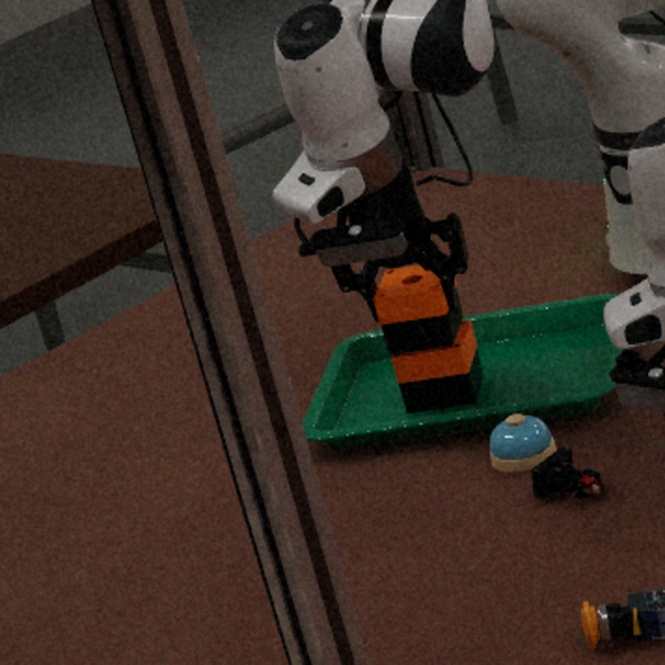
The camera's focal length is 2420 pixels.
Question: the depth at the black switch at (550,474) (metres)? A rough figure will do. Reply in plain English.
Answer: 2.3 meters or so.

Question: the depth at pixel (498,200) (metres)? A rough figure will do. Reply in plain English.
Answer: 3.1 meters or so.

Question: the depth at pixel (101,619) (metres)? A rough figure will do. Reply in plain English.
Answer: 2.3 meters or so.

